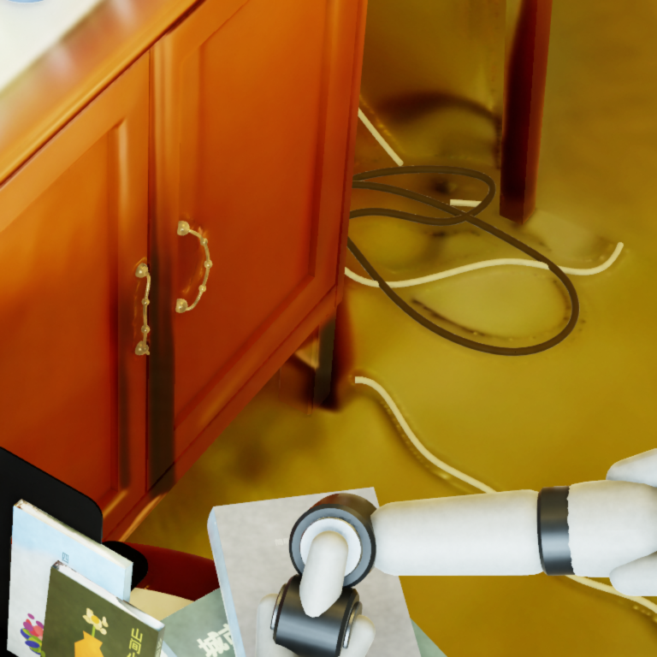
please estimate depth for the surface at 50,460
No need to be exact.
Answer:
About 2.4 metres.
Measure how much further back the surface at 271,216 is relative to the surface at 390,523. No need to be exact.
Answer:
Roughly 0.7 metres.
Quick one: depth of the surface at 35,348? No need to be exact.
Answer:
Estimated at 2.2 metres.
